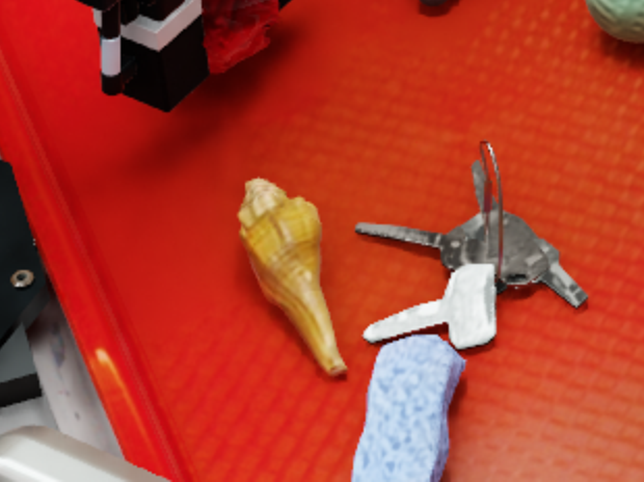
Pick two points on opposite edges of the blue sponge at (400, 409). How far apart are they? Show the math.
Actual span ≈ 2.7 cm
Endpoints: (367, 403), (446, 418)
Span in the image = sqrt((446 - 367)^2 + (418 - 403)^2) = 80 px
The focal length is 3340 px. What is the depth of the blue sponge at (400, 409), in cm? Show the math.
Depth = focal length * actual span / span in the image = 3340 * 2.7 / 80 = 112.7 cm
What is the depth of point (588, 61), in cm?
126.4
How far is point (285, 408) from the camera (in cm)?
113.9
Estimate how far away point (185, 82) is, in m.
1.21
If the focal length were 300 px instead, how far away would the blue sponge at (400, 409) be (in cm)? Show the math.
Depth = focal length * actual span / span in the image = 300 * 2.7 / 80 = 10.1 cm
